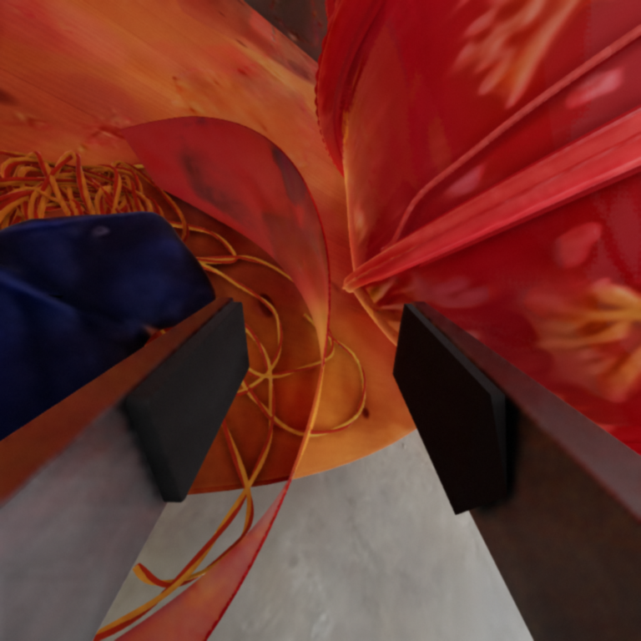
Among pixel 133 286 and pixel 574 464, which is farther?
pixel 133 286

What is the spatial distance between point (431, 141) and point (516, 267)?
0.074 meters

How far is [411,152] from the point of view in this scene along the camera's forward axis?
0.128 m

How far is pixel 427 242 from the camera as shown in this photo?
10.7cm

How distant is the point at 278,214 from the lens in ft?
0.577

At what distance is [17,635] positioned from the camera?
0.068ft

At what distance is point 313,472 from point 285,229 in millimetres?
187

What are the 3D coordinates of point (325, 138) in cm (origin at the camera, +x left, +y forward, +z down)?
(-0.5, 23.5, -17.9)

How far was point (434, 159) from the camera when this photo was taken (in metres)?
0.118

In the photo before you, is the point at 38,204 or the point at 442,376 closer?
the point at 442,376

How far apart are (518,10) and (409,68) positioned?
0.153 feet

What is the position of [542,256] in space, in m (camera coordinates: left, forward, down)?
(-0.092, 0.099, -0.027)

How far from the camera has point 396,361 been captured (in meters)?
0.073

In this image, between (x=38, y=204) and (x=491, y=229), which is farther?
(x=38, y=204)

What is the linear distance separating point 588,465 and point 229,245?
0.259m

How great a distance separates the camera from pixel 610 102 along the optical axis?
0.080 meters

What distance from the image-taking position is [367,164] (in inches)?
6.42
